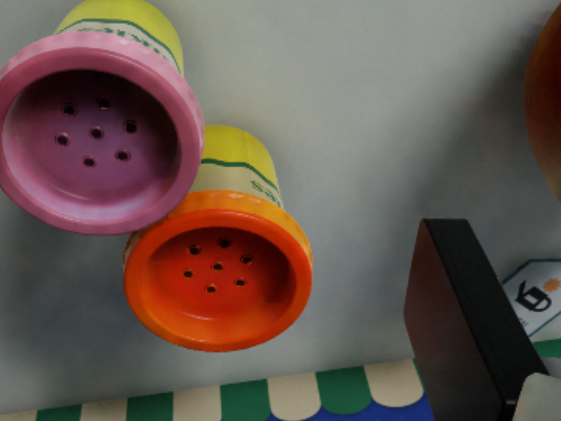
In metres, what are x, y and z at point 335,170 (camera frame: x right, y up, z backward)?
(0.018, 0.013, -0.227)

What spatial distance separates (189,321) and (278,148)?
2.49 inches

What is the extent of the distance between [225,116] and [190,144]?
0.06 metres

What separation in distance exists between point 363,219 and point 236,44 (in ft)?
0.26

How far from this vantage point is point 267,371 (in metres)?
0.28

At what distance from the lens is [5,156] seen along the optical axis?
0.15m

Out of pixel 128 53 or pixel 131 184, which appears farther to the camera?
pixel 131 184

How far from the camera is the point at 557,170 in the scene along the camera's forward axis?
17.3 centimetres

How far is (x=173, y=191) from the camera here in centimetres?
16.0

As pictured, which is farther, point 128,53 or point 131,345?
point 131,345

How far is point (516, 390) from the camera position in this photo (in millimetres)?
77

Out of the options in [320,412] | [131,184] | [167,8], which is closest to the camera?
[131,184]

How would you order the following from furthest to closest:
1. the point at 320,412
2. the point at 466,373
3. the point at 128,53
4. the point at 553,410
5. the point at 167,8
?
the point at 320,412 → the point at 167,8 → the point at 128,53 → the point at 466,373 → the point at 553,410

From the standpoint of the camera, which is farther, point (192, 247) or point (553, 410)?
point (192, 247)

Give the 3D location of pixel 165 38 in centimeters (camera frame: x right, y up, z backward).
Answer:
(-3.0, 4.6, -17.6)

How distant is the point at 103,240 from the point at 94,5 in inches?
3.56

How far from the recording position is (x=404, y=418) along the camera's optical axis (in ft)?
0.86

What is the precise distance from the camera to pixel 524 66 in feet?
0.69

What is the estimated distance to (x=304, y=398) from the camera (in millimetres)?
275

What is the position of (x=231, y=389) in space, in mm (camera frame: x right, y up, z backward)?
(-21, -73, -283)

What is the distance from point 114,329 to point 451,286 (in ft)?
0.64

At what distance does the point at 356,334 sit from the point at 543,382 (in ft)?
0.70

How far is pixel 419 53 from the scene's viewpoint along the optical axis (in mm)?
205
